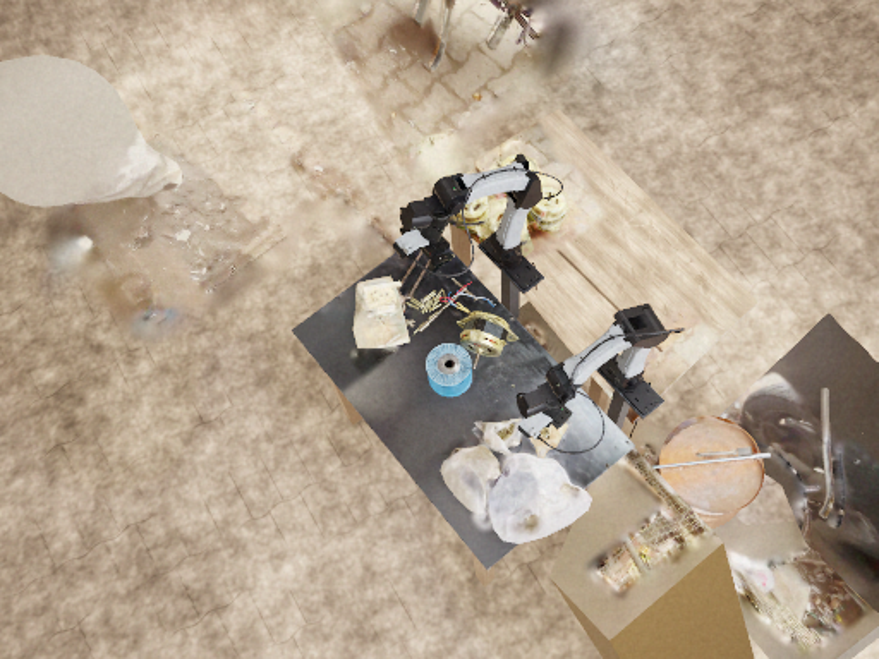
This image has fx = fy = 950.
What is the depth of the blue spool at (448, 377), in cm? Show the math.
True span ≈ 15.4 cm
Edge pixels: (448, 343), (448, 396)
Span in pixels = 396 − 343 = 53 px
Depth = focal length × true span / span in pixels = 950 × 15.4 / 53 = 276.0 cm
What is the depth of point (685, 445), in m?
2.92
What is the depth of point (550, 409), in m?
2.45
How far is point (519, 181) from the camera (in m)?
2.39
